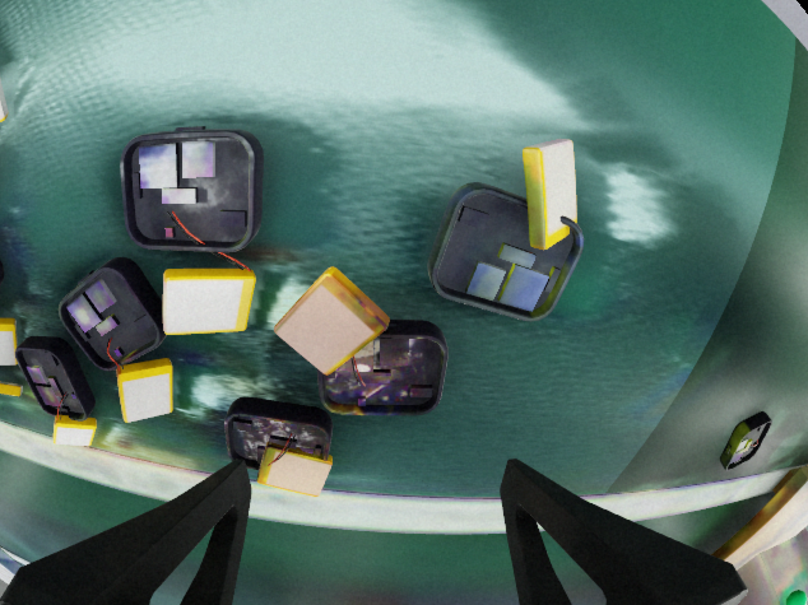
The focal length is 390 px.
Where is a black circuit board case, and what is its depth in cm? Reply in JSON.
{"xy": [286, 452], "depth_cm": 17.7}
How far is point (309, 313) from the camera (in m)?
0.126
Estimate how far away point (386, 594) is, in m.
0.328
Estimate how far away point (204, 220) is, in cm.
11.9
